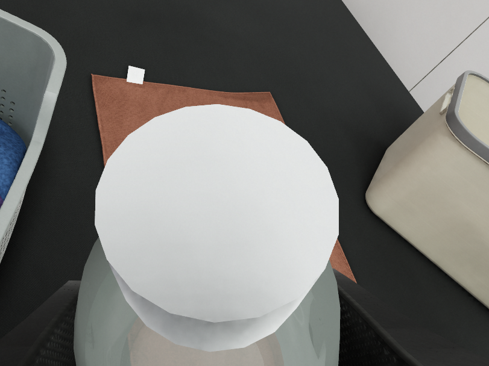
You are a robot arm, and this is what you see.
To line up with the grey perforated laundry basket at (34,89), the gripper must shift left.
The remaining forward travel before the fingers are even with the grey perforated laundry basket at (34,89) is 12 in.
